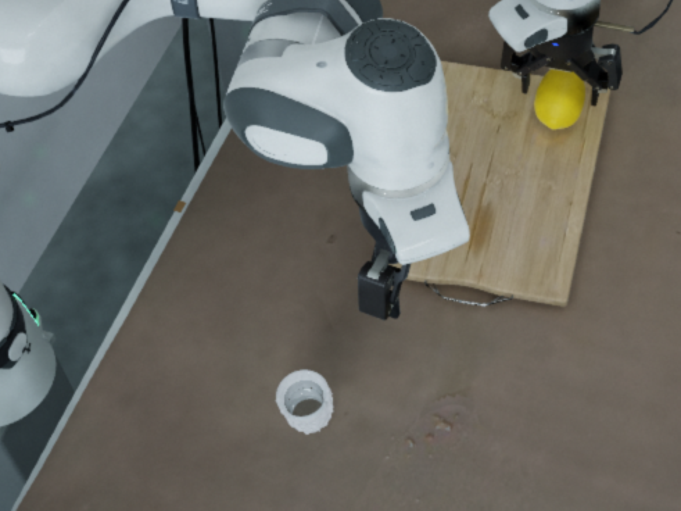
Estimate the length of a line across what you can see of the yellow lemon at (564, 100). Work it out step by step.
True size: about 6.2 cm
Edge pixels: (535, 95), (583, 104)
Size in the image = sqrt((583 - 535)^2 + (104 - 95)^2) = 49 px
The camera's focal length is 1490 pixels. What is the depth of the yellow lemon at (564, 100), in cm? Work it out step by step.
Depth = focal length * true size / size in the image = 1490 * 6.2 / 49 = 188.5 cm
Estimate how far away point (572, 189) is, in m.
1.865
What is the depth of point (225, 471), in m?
1.671
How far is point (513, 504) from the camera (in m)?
1.637
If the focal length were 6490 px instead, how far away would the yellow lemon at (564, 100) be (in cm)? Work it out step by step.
Depth = focal length * true size / size in the image = 6490 * 6.2 / 49 = 821.2 cm
